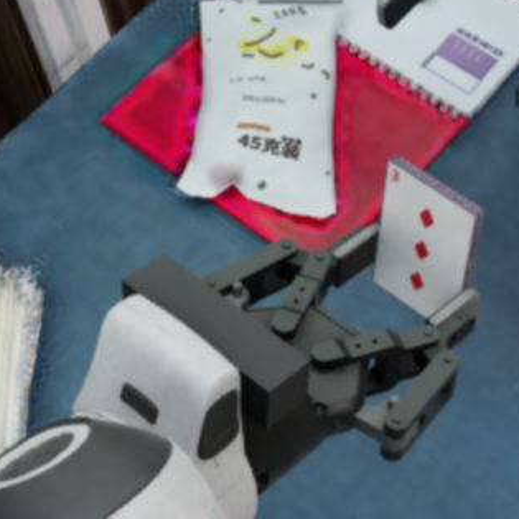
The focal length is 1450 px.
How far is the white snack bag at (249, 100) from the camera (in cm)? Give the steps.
True size: about 10.1 cm
Endpoints: (202, 95), (334, 109)
Size in the image = sqrt((334 - 202)^2 + (109 - 95)^2) = 133 px
Distance from the camera = focal length * true size / size in the image = 1450 * 10.1 / 133 = 110.1 cm
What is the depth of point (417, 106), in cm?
110.0
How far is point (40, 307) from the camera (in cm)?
100.2
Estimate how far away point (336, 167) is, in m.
1.07
